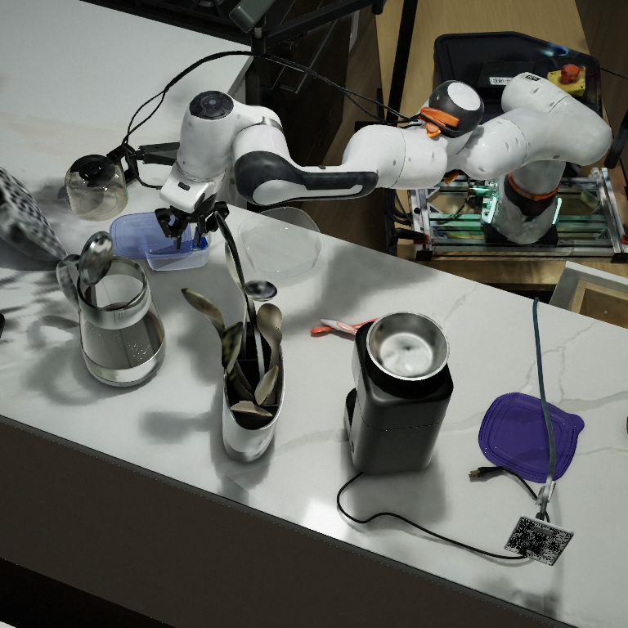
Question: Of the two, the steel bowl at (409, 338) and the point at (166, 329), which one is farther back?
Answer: The point at (166, 329).

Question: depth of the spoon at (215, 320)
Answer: Approx. 1.57 meters.

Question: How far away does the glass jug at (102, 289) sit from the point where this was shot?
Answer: Approx. 1.74 meters.

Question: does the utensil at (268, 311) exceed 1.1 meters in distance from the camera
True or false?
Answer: True.

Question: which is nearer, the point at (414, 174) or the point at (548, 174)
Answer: The point at (414, 174).

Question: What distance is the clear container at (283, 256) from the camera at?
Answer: Approx. 1.97 meters.

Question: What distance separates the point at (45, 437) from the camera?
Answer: Approx. 1.73 meters.

